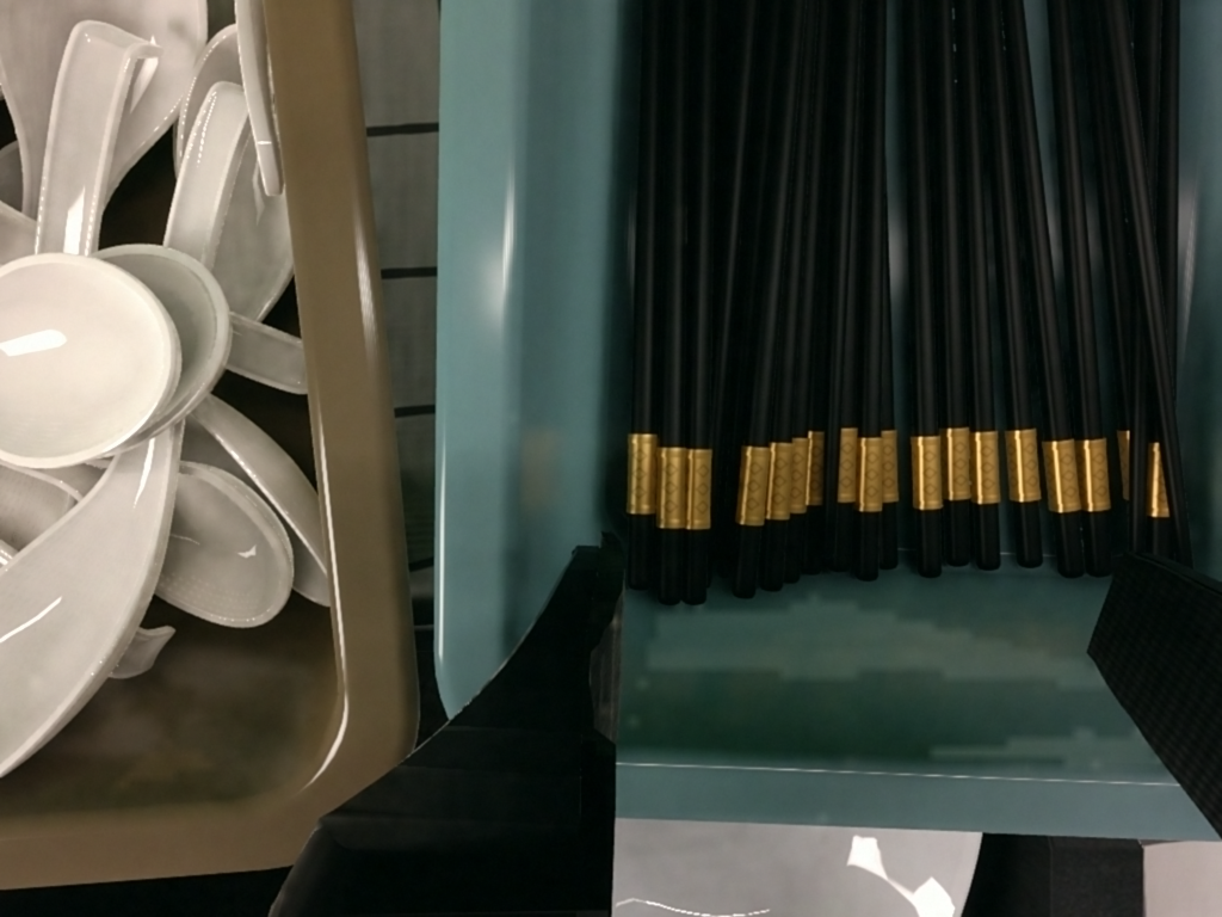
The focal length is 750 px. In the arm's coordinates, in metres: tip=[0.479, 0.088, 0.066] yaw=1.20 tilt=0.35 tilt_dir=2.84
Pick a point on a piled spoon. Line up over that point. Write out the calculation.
Piled spoon: pixel (98, 114)
Going straight down, the gripper lands at: (764, 510)
Gap right in the picture ≈ -0.150 m
Gap up in the picture ≈ 0.089 m
Picture right, in the arm's axes = (cos(yaw), sin(yaw)) = (cos(1.20), sin(1.20)) = (0.362, 0.932)
Picture up, in the arm's axes = (-sin(yaw), cos(yaw)) = (-0.932, 0.362)
Move = gap right × picture right + gap up × picture up = -0.150 × (0.362, 0.932) + 0.089 × (-0.932, 0.362) = (-0.137, -0.108) m
New position = tip + move = (0.479, 0.088) + (-0.137, -0.108) = (0.342, -0.020) m
Length of the move = √((-0.137)² + (-0.108)²) = 0.174 m
Lined up to begin with (within 0.02 m)? 0.174 ≥ 0.02, so no
